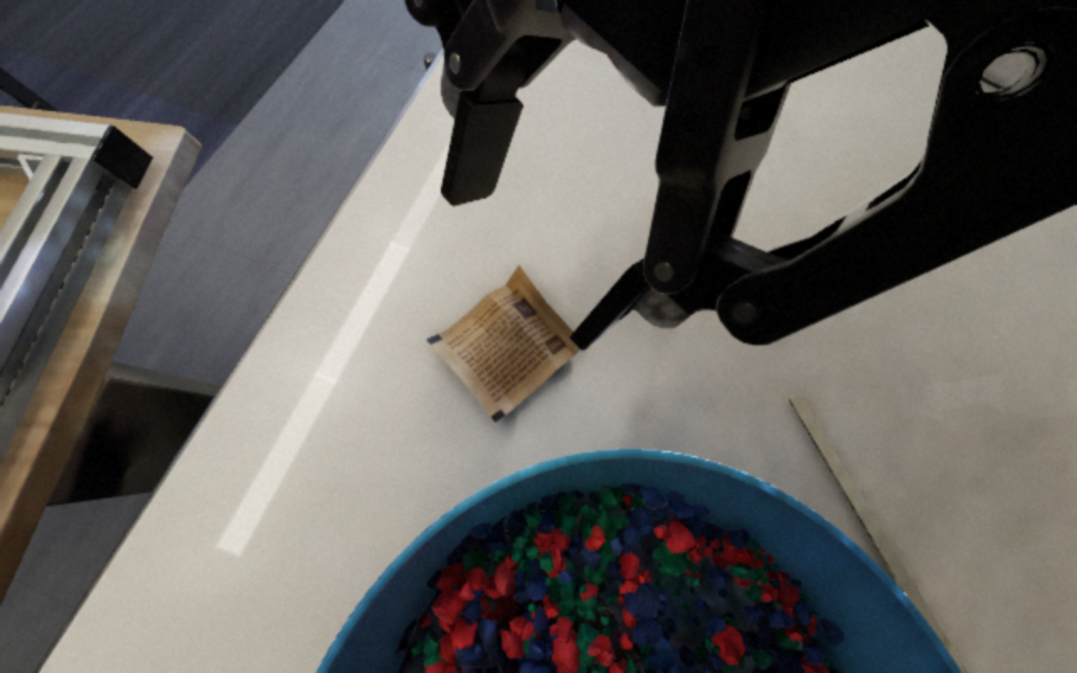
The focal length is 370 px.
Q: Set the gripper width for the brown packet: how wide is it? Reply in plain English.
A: The estimated width of the brown packet is 5.5 cm.
